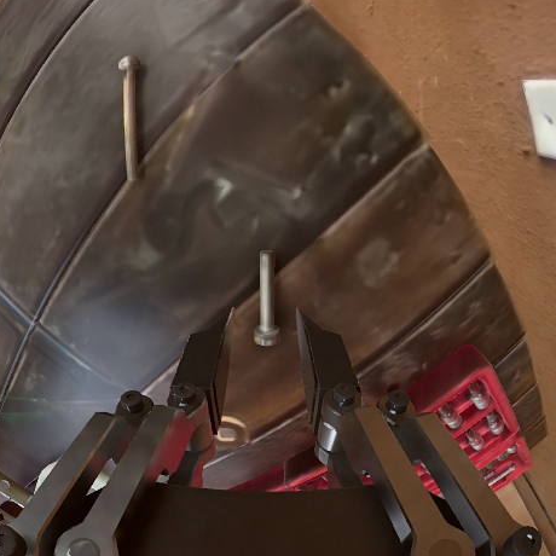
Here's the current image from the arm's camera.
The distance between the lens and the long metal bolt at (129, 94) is ninety-eight millimetres.
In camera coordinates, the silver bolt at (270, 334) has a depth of one hundred thirty-nine millimetres.
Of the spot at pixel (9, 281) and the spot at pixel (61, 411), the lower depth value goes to the spot at pixel (9, 281).
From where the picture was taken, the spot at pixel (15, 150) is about one hundred six millimetres away.
